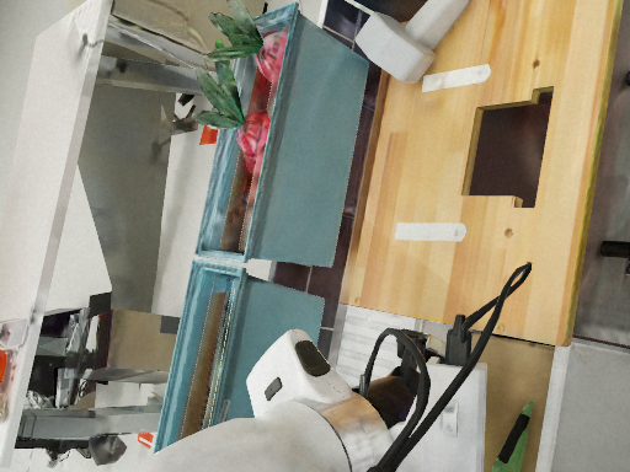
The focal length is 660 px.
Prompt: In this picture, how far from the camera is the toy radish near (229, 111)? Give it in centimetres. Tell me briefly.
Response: Around 66.1 cm.

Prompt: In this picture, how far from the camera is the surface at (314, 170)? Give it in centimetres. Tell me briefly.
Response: Around 68.7 cm.

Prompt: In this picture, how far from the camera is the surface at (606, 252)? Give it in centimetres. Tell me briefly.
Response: Around 59.1 cm.

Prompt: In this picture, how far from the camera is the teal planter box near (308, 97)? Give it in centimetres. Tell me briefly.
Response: Around 67.6 cm.

